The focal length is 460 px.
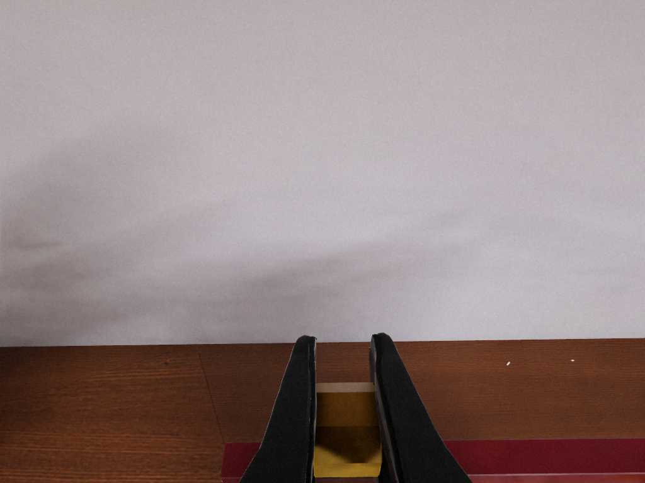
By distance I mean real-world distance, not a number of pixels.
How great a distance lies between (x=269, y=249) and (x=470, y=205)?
141 millimetres

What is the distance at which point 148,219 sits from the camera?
0.30m

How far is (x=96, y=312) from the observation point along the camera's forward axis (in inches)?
15.81

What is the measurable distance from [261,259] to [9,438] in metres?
0.29

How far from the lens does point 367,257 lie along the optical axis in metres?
0.34

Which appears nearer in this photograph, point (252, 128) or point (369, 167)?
point (252, 128)

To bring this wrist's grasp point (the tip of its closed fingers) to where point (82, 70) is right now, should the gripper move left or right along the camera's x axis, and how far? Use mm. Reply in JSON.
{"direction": "left", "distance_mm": 117}

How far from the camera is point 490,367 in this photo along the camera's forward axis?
43.9 cm

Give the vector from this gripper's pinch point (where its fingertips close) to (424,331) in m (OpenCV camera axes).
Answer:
(0.092, 0.058, 0.327)

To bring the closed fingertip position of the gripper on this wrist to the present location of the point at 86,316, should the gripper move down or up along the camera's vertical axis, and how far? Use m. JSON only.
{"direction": "down", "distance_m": 0.039}

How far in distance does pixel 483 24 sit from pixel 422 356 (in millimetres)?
325

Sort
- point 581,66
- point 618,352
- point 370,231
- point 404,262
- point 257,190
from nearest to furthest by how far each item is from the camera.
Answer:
point 581,66 < point 257,190 < point 370,231 < point 404,262 < point 618,352

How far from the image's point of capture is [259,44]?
8.04 inches

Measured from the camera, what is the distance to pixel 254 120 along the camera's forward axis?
9.34 inches

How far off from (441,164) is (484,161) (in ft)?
0.08

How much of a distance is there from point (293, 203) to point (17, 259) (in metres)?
0.21

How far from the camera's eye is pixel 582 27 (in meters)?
0.20

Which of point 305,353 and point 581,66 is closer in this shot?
point 305,353

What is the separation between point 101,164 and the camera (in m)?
0.26

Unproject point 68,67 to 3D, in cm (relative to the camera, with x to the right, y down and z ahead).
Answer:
(-11.7, -8.1, 21.2)

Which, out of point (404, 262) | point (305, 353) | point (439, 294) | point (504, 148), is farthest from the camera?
point (439, 294)

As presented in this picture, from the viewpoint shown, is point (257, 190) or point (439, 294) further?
point (439, 294)

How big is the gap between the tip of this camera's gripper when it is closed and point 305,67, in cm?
14.9

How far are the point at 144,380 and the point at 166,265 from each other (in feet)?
0.51

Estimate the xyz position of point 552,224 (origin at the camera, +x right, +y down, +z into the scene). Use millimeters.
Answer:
(155, -12, 309)

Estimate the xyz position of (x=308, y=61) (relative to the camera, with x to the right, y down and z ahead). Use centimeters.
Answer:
(-0.6, -8.3, 21.1)

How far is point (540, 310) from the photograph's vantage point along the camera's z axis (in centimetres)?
40.8
